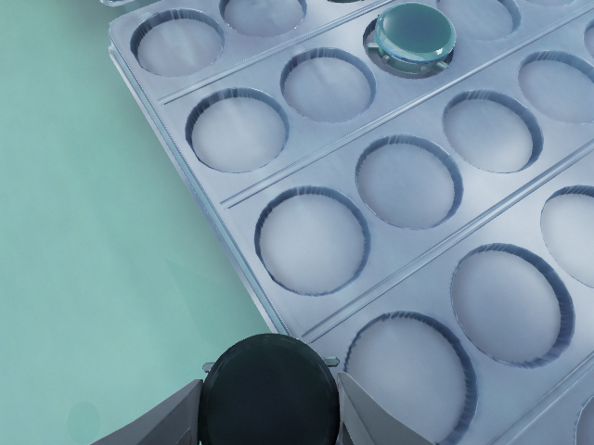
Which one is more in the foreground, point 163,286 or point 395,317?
Point 395,317.

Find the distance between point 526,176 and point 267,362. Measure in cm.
14.9 centimeters.

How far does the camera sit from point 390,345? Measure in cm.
14.1 centimeters.

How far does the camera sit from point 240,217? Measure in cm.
15.4 centimeters.

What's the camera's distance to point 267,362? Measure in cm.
10.9 centimeters.

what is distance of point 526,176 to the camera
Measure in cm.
16.6 centimeters.

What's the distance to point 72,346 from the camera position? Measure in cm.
19.9 centimeters.

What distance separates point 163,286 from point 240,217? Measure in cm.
8.8 centimeters.

